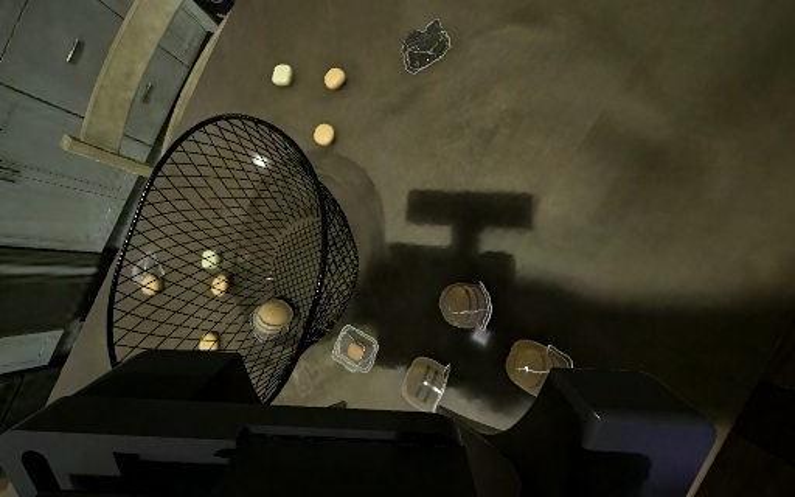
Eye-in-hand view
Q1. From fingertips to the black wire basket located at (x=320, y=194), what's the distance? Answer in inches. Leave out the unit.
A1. 5.0

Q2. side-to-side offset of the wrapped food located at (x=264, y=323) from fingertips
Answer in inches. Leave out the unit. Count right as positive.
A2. -4.7

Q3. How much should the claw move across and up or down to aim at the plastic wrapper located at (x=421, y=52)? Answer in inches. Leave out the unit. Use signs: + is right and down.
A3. (+1.0, -9.7)

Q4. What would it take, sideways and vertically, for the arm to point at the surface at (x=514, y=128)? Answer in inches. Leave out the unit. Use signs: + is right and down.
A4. (+4.1, -6.7)

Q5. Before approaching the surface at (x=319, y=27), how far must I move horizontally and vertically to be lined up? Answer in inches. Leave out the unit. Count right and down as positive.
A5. (-3.8, -12.1)

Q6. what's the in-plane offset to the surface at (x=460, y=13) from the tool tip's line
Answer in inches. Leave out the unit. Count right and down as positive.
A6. (+2.5, -11.3)

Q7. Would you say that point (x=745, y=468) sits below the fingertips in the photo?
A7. yes

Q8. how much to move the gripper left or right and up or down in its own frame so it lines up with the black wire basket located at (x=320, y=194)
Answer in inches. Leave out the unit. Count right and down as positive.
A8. (-1.5, -4.7)

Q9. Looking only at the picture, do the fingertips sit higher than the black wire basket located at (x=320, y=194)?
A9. no

